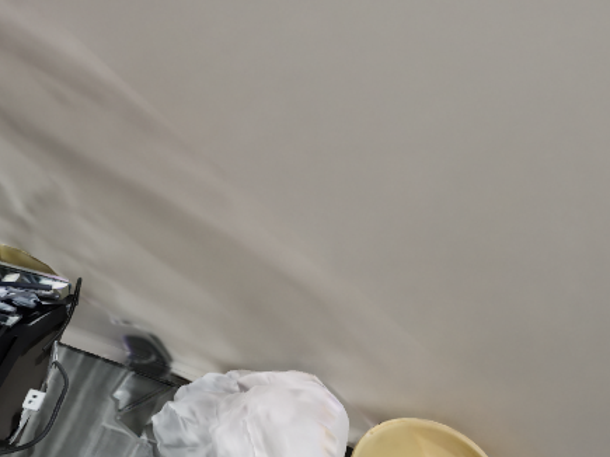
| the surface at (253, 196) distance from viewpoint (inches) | 36 |
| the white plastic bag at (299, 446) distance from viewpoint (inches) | 36 |
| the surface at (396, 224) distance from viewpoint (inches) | 36 |
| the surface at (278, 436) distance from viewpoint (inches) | 36 |
